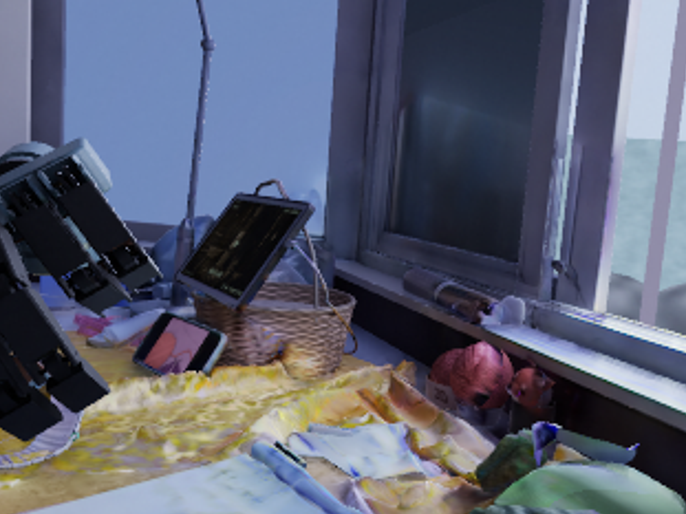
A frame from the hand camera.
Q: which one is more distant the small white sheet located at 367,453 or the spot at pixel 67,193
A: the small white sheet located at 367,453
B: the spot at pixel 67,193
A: A: the small white sheet located at 367,453
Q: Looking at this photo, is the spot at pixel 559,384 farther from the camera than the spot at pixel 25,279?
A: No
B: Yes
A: B: Yes
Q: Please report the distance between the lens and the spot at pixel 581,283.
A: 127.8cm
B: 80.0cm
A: B: 80.0cm
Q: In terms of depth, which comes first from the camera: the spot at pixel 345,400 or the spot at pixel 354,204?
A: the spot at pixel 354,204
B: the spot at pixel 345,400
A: B: the spot at pixel 345,400
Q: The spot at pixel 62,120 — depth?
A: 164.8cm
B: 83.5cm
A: A: 164.8cm
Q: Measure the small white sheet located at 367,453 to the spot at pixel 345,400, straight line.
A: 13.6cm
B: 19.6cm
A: A: 13.6cm
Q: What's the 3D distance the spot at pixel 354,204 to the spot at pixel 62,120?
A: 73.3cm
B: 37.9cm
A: A: 73.3cm
